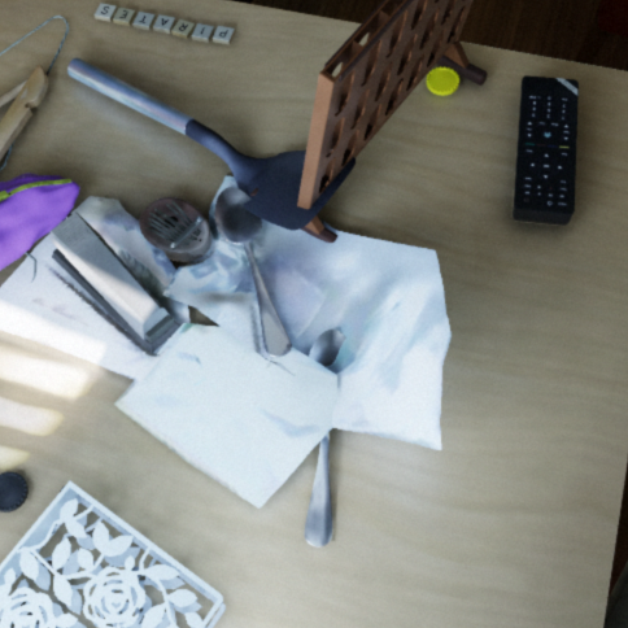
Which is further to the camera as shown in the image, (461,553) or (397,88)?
(397,88)

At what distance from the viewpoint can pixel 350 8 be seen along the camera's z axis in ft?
6.756

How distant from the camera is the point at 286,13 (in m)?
1.050

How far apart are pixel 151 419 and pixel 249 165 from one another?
0.272 metres

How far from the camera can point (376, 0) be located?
6.780 ft

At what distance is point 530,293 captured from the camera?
0.877 m

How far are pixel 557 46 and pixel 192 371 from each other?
55.85 inches

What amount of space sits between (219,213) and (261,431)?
22.5 cm

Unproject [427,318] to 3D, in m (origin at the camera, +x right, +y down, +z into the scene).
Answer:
(0.089, 0.004, 0.774)

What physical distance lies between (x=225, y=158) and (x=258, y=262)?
116 mm

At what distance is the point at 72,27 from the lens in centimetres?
105.3

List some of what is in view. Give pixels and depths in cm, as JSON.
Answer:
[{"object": "spatula", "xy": [282, 183], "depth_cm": 91.3}, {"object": "brown game rack", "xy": [423, 46], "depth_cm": 86.2}, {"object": "grey metal block", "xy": [126, 305], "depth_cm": 83.7}, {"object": "napkin", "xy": [66, 322], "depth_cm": 87.2}, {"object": "purple pencil case", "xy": [25, 213], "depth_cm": 89.5}]

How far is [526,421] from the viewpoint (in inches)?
32.31

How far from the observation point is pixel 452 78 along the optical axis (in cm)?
99.2

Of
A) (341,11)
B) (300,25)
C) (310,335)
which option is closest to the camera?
(310,335)

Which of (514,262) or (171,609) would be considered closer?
(171,609)

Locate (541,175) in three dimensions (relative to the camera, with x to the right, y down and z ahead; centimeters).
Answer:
(20.9, -12.7, 90.2)

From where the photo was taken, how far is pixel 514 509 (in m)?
0.786
